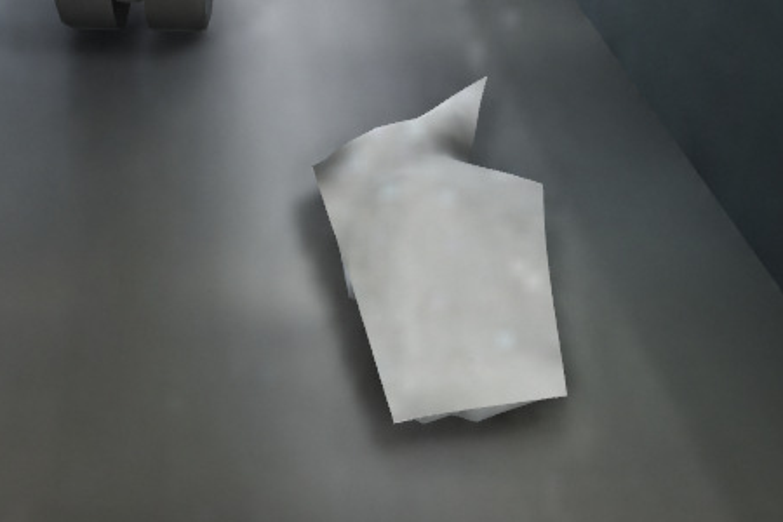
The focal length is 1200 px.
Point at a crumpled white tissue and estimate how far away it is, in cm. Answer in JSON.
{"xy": [475, 350], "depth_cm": 24.8}
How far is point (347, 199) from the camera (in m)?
0.291
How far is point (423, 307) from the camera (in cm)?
25.8
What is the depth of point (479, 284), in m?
0.263
